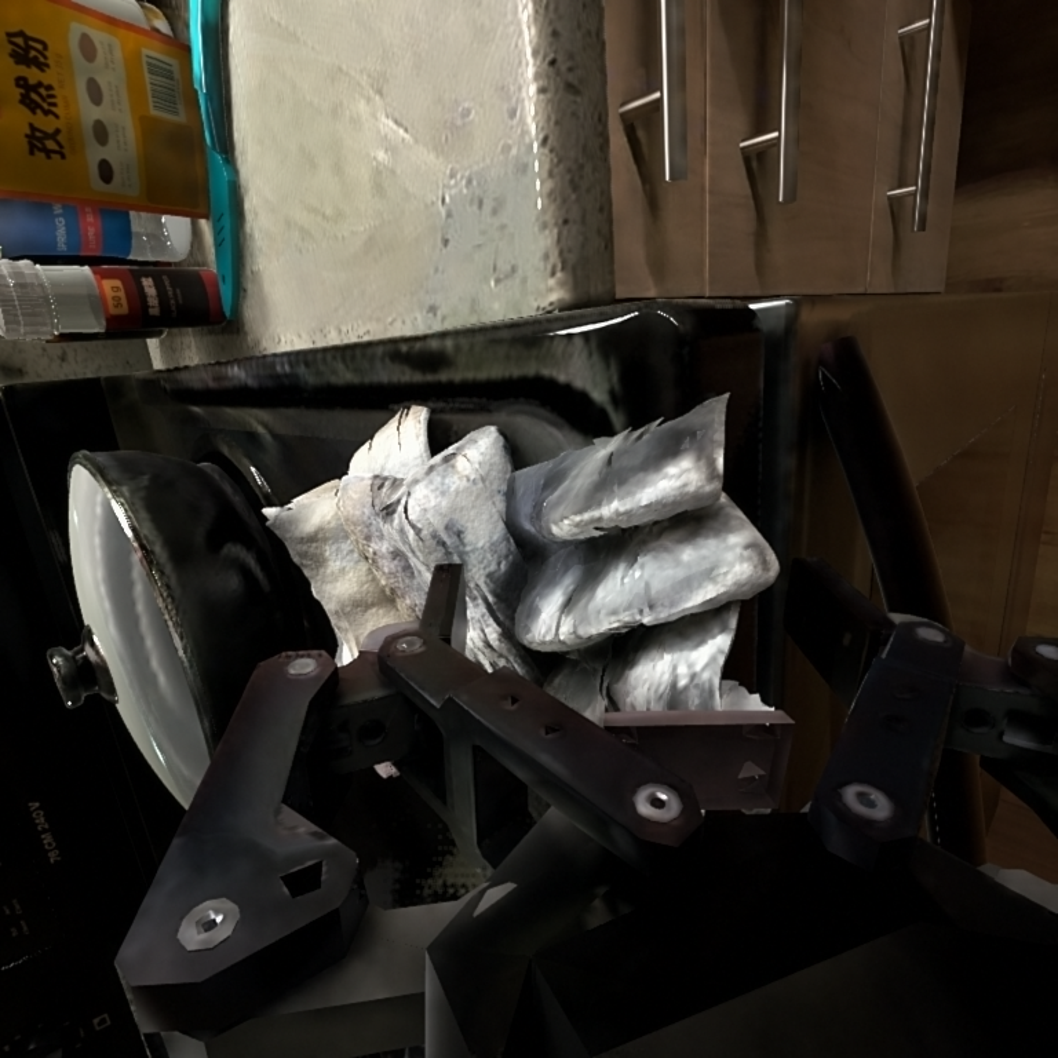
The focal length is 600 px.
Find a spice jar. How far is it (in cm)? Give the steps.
Position in the image: (131, 302)
Edges: (111, 331), (114, 266)
Apparent size = √((114 − 111)² + (331 − 266)²) = 65 px
Actual size ≈ 4.4 cm
Distance = focal length × actual size / apparent size = 600 × 4.4 / 65 = 40.6 cm
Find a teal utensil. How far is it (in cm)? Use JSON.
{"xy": [212, 101], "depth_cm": 37.7}
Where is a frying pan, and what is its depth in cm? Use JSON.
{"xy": [175, 528], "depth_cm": 33.0}
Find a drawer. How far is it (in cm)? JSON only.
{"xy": [937, 47], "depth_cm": 51.3}
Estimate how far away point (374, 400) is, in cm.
25.0
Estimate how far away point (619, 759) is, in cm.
7.9
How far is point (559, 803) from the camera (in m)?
0.077
